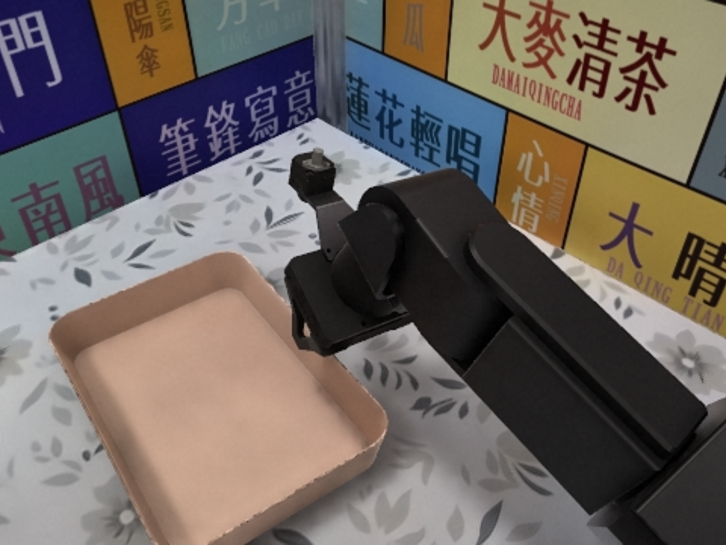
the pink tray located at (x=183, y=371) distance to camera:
24.5 in
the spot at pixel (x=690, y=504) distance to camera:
13.0 in
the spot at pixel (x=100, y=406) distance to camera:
23.4 in
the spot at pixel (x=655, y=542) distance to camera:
13.2 in
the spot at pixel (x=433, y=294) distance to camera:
15.9 in
